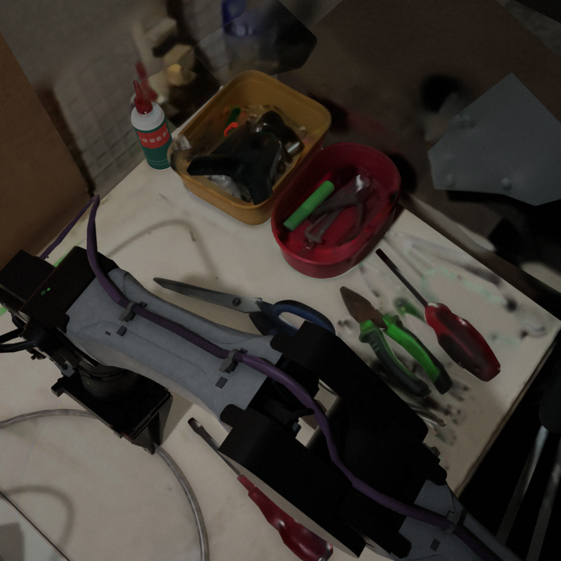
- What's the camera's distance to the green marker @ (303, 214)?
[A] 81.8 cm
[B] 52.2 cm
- A
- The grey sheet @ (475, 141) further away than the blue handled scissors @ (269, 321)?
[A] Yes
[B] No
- A
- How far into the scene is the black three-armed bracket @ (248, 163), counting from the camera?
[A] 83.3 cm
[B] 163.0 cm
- A
